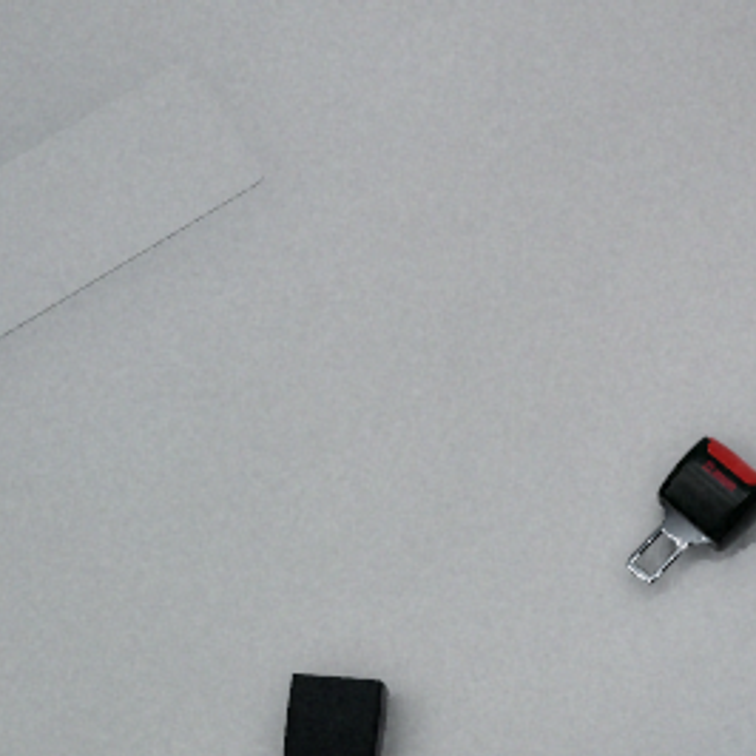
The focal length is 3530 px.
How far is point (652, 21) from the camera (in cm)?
201.7
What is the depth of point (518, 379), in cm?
194.0
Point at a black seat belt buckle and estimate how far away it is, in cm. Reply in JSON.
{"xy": [353, 720], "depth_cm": 183.7}
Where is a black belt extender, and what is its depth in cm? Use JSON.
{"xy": [723, 481], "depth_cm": 188.6}
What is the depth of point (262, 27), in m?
2.015
